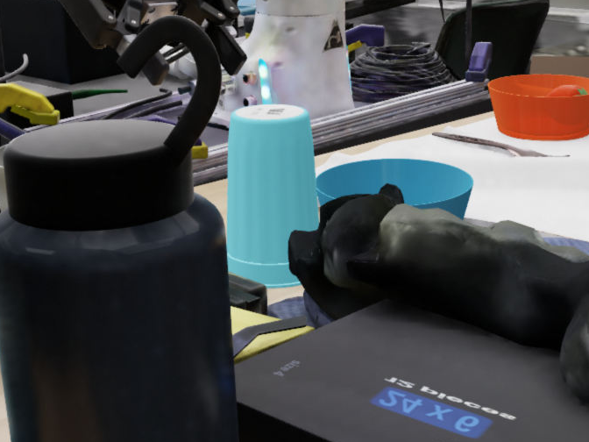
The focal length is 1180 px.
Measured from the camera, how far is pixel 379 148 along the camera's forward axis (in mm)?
1157

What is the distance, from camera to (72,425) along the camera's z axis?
0.413 metres

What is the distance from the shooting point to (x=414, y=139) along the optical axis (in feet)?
3.945

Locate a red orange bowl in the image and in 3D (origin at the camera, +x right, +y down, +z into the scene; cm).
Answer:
(528,105), at (23.1, -11.4, 116.6)

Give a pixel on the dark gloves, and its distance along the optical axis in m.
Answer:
(343, 269), 0.650 m

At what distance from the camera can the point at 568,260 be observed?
583mm

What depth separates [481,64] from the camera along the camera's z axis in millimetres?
1613

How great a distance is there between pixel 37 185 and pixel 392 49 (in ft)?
4.358

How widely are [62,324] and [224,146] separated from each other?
926 millimetres

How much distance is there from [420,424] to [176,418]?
0.420 ft

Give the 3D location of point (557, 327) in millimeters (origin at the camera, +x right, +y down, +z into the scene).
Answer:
(126, 51, 565)

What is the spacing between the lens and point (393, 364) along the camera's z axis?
562mm

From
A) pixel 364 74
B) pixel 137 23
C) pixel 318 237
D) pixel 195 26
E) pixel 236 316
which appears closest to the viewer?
pixel 195 26

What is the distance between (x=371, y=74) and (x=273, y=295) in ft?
2.795

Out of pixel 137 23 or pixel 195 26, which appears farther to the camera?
pixel 137 23

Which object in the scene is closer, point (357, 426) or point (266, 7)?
point (357, 426)

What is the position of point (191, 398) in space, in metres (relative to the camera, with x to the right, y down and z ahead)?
(-0.037, 0.063, 0.421)

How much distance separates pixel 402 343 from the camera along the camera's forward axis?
58.5 cm

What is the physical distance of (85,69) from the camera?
1.775 meters
